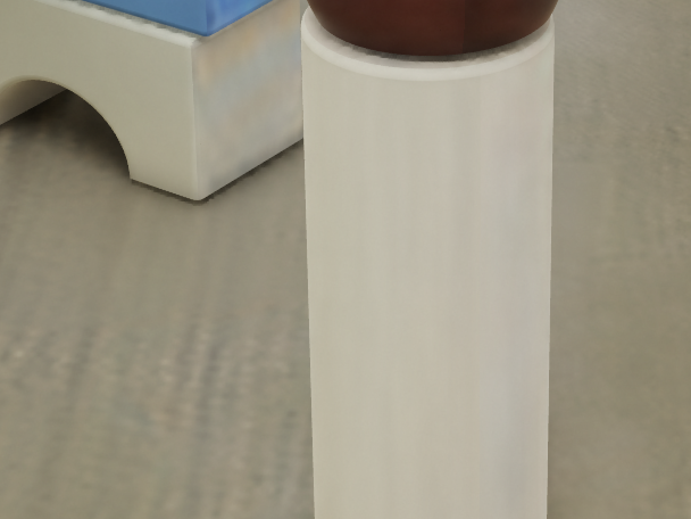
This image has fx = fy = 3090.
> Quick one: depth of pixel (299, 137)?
530 millimeters
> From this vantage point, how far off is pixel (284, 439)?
448 millimeters
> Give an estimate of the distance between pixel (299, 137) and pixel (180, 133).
30 millimeters
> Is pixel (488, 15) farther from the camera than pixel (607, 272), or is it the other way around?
pixel (607, 272)
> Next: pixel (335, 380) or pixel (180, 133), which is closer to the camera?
pixel (335, 380)
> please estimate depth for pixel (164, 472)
441 millimeters
